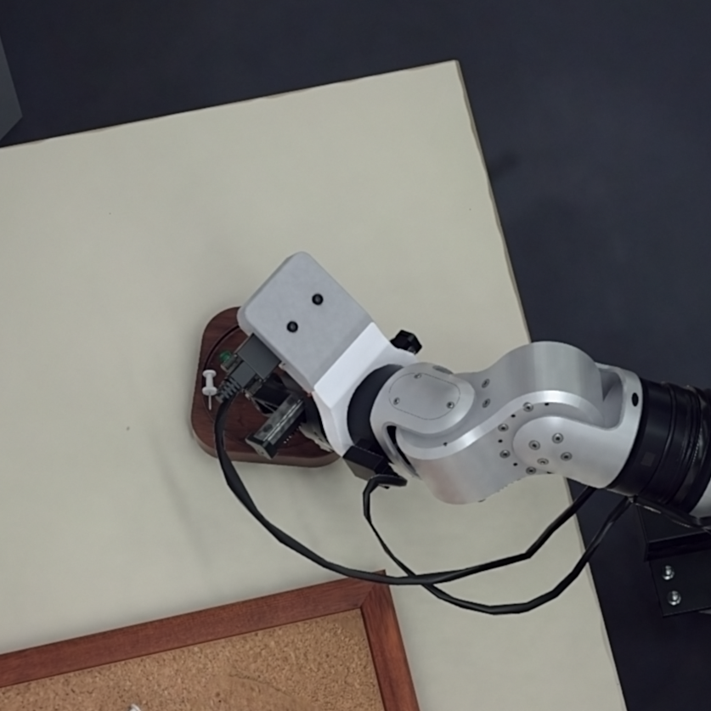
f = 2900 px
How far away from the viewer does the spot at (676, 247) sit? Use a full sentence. The camera sees the spot at (676, 247) at a depth of 253 cm.
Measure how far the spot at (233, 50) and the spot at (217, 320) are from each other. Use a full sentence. A straight line from the spot at (233, 50) to the spot at (217, 320) would be 104 cm long.
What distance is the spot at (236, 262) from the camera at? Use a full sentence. Measured from the camera, the spot at (236, 262) is 166 cm away.
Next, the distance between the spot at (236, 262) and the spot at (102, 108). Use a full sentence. A straight line from the spot at (236, 262) to the spot at (102, 108) would be 98 cm long.
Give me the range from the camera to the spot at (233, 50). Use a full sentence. From the viewpoint of this photo, the spot at (233, 50) is 263 cm away.
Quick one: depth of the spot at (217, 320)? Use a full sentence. In camera coordinates, the spot at (217, 320) has a depth of 163 cm.
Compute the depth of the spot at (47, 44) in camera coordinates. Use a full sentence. In camera coordinates, the spot at (47, 44) has a depth of 264 cm.
